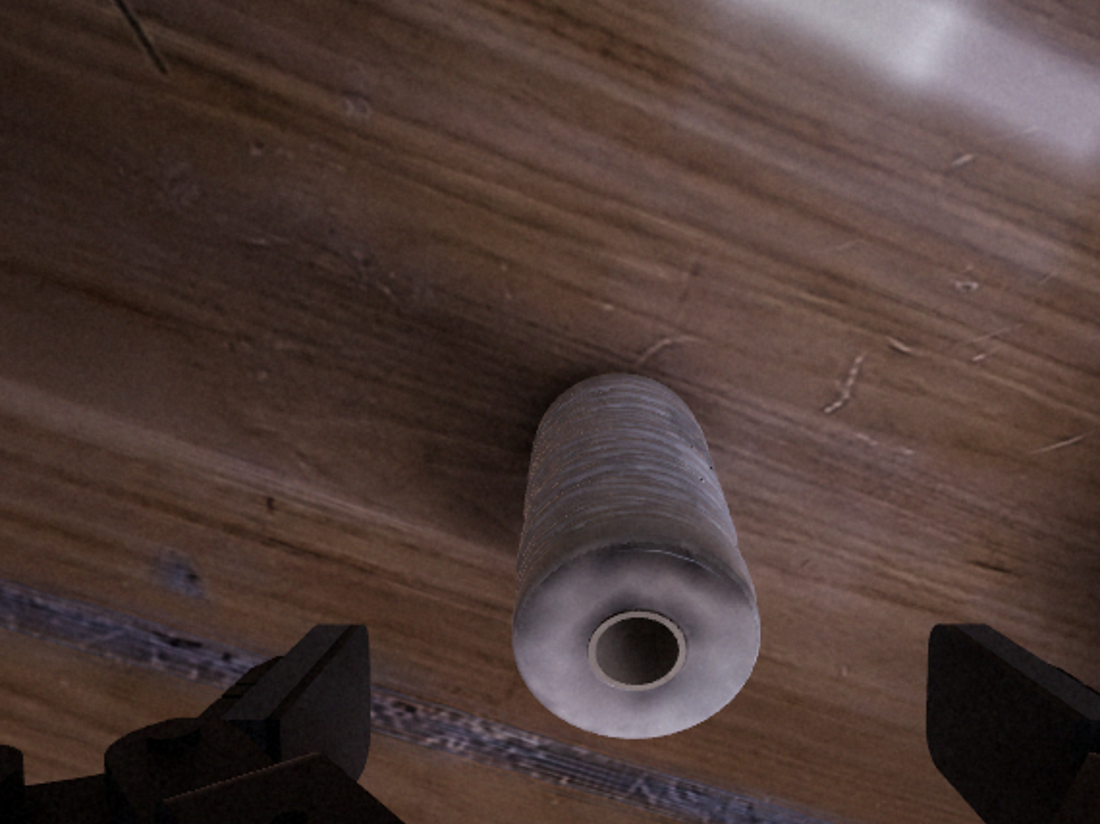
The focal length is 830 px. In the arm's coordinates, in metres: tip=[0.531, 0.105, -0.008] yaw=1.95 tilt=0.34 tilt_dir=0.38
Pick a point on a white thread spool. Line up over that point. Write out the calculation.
White thread spool: at (612, 570)
Spot straight below the gripper: (633, 563)
Error right in the image: about -0.005 m
Error up in the image: about -0.001 m
Image right, in the arm's axes = (cos(yaw), sin(yaw)) = (cos(1.95), sin(1.95)) = (-0.370, 0.929)
Image up, in the arm's axes = (-sin(yaw), cos(yaw)) = (-0.929, -0.370)
Move = error right * image right + error up * image up = -0.005 * (-0.370, 0.929) + (-0.001) * (-0.929, -0.370) = (0.003, -0.004) m
Target = tip + move = (0.531, 0.105) + (0.003, -0.004) = (0.534, 0.101) m
Length of the move = sqrt(0.003^2 + (-0.004)^2) = 0.005 m
Lined up to begin with (within 0.02 m)? 0.005 < 0.02, so yes
